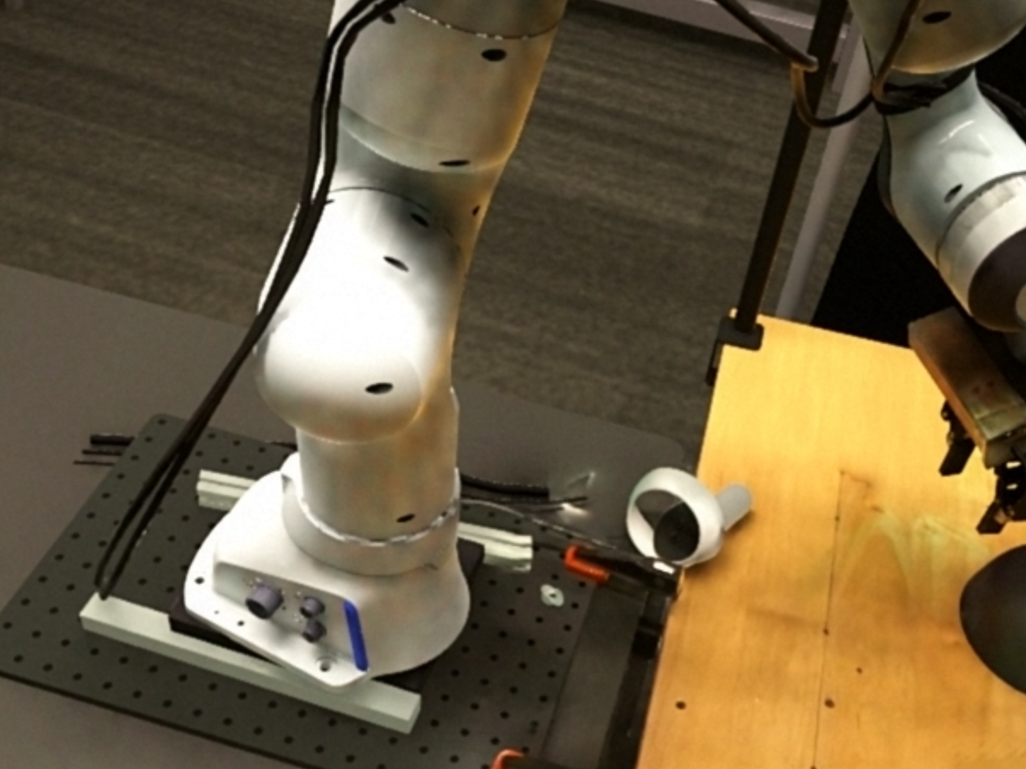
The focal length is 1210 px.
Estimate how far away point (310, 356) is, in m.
0.635
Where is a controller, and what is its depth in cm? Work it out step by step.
Position in the image: (681, 533)
Edge pixels: (628, 506), (728, 528)
Size in the image = sqrt((728 - 628)^2 + (528 - 506)^2) = 102 px
True size: about 9.7 cm
Depth = focal length * true size / size in the image = 1210 * 9.7 / 102 = 115.1 cm
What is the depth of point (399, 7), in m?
0.566
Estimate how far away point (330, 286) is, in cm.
64.2
